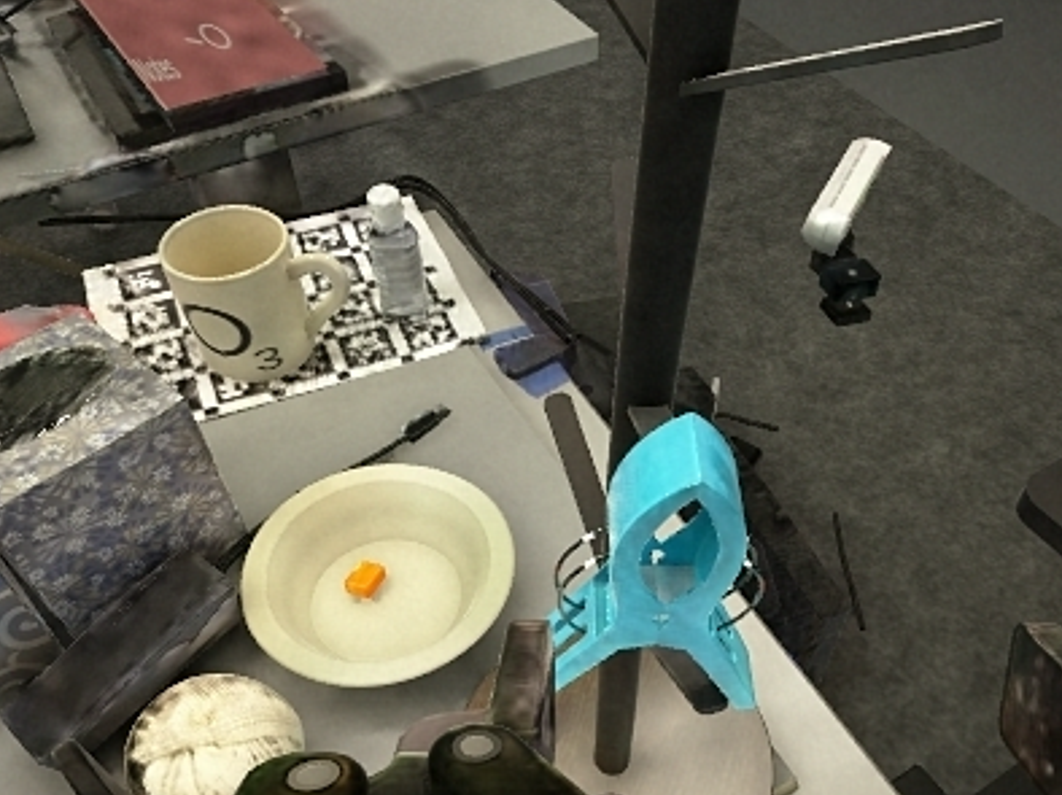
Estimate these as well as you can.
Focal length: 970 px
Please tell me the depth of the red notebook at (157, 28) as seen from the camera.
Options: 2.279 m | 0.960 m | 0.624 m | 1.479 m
0.960 m
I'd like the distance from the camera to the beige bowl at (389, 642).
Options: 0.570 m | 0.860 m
0.570 m
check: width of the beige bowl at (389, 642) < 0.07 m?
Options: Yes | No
No
